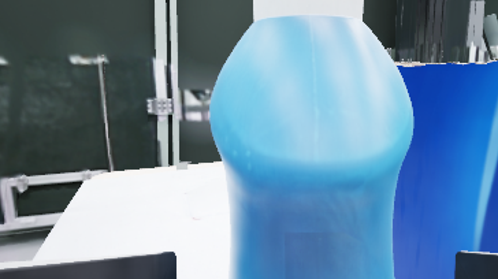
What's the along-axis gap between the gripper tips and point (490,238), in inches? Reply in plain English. Depth-wise, along the approach, point (490,238) lies in front of the fingers by 1.7 inches.
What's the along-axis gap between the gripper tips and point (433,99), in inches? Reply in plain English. Depth-wise, along the approach, point (433,99) lies in front of the fingers by 2.9 inches.
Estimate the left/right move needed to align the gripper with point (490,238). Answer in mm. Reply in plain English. In the left-right direction, point (490,238) is displaced from the claw by 76 millimeters to the right.
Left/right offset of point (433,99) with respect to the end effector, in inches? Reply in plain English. To line the gripper up with point (433,99), it needs to move 2.4 inches to the right.
